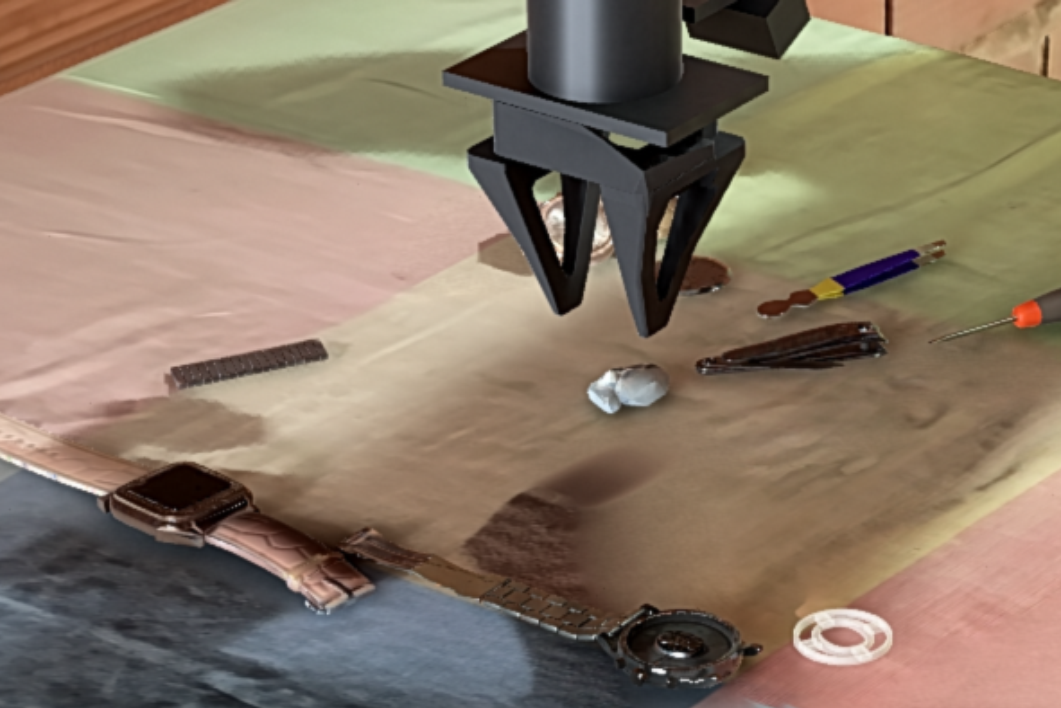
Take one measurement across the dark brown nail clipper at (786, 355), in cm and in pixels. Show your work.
Real size ≈ 7.9 cm
Edges: (698, 373), (882, 336)
Apparent size = √((882 - 698)² + (373 - 336)²) = 188 px
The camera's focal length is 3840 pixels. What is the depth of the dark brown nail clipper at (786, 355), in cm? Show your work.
Depth = focal length × real size / apparent size = 3840 × 7.9 / 188 = 161.4 cm
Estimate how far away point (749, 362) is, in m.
1.588
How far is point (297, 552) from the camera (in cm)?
144.0
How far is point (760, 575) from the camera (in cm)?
143.7
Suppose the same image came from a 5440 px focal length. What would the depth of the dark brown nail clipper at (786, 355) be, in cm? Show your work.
Depth = focal length × real size / apparent size = 5440 × 7.9 / 188 = 228.6 cm
